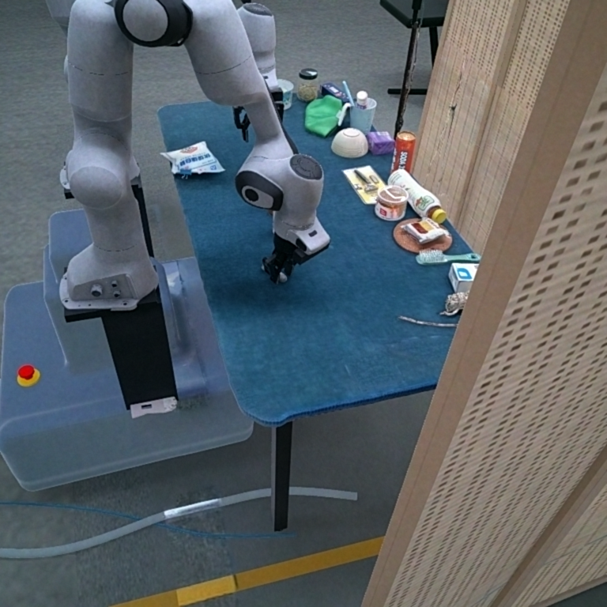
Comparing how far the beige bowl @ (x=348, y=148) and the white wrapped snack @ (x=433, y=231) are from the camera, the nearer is the white wrapped snack.
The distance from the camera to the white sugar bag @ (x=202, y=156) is 1.78 m.
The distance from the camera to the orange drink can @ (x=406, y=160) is 1.74 m.
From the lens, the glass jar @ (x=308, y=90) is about 2.13 m away.
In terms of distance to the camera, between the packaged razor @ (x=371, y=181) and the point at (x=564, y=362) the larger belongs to the packaged razor @ (x=371, y=181).
